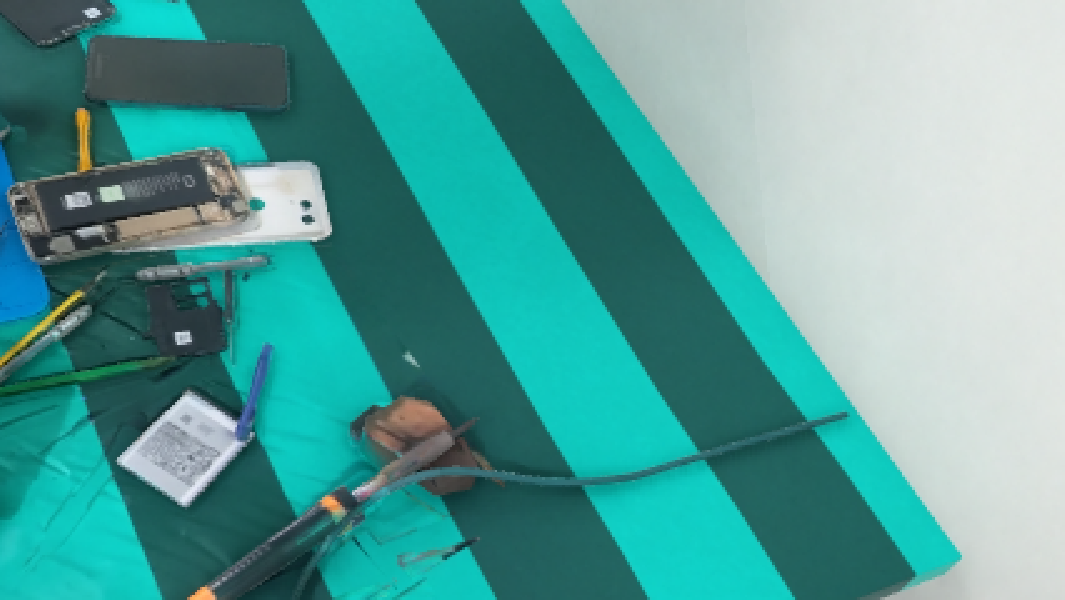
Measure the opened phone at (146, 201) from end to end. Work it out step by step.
Actual span: about 15.5 cm
Opposite edges: (17, 227), (239, 183)
Apparent span = sqrt((239 - 17)^2 + (227 - 183)^2) = 226 px
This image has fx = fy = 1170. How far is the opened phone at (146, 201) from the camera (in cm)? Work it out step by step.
Depth = focal length * actual span / apparent span = 1170 * 15.5 / 226 = 80.2 cm
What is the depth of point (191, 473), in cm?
71.0
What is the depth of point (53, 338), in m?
0.747
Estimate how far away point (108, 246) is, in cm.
78.7
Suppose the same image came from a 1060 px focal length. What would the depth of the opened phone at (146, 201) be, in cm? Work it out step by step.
Depth = focal length * actual span / apparent span = 1060 * 15.5 / 226 = 72.7 cm
